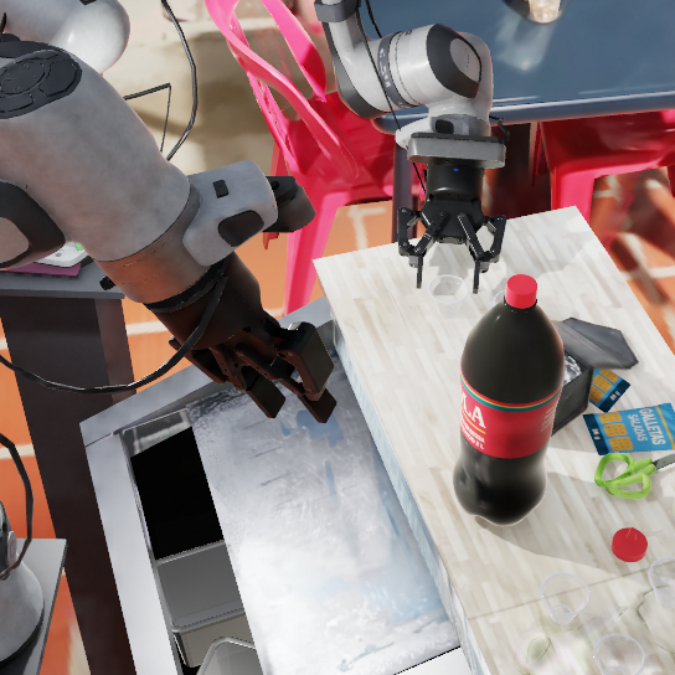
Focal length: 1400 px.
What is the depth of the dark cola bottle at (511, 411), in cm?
144.5
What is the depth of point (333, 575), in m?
1.654
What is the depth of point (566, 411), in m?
1.653
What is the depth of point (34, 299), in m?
1.852
